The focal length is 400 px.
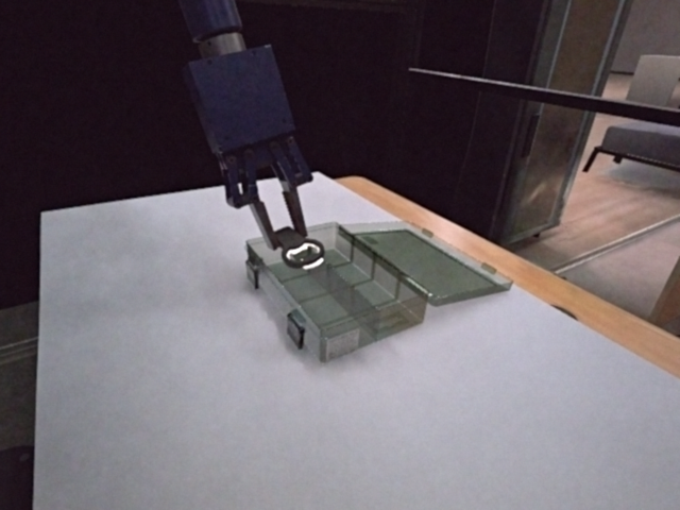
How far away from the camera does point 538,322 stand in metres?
0.439

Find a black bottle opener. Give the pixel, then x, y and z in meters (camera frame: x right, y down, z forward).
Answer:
(294, 239), at (-0.050, -0.017, 0.441)

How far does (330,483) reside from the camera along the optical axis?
274mm

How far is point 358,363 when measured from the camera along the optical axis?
0.374 metres

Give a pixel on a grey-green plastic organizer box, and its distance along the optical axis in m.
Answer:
[396,269], 0.450 m

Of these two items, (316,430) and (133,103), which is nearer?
(316,430)

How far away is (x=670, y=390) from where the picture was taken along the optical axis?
360 millimetres

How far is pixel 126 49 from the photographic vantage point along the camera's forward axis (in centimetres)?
128.2

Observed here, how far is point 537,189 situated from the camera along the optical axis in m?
1.838

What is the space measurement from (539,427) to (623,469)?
0.058 meters

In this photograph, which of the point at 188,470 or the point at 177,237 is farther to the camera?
the point at 177,237

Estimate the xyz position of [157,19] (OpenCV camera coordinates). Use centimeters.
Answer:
(-57.3, -74.0, 126.3)

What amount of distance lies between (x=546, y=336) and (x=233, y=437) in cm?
32.2

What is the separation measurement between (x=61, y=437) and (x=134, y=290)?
0.192 meters

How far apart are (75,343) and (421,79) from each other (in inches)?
56.57

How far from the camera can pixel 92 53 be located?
1215 millimetres

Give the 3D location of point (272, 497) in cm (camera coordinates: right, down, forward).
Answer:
(-4.4, 16.0, 26.4)

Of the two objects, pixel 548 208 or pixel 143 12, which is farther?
pixel 548 208

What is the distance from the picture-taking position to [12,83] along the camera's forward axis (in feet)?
3.833
